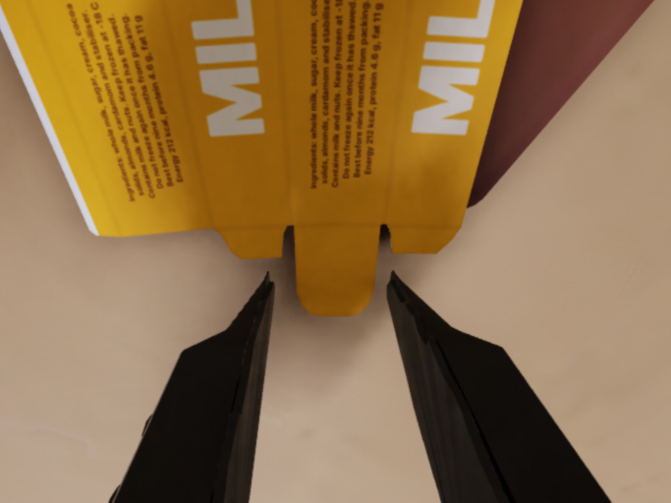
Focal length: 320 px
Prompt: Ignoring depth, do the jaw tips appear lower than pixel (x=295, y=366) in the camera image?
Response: No.

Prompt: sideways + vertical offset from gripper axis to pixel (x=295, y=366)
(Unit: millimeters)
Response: You'd move 12 millimeters to the left and 49 millimeters down.

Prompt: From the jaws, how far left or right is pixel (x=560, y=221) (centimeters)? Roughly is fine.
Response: Roughly 8 centimeters to the right for pixel (x=560, y=221).

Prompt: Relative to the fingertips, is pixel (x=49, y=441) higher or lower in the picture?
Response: In the picture, pixel (x=49, y=441) appears lower than the fingertips.

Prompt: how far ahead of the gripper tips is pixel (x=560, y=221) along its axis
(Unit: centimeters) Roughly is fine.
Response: About 2 centimeters, forward only.

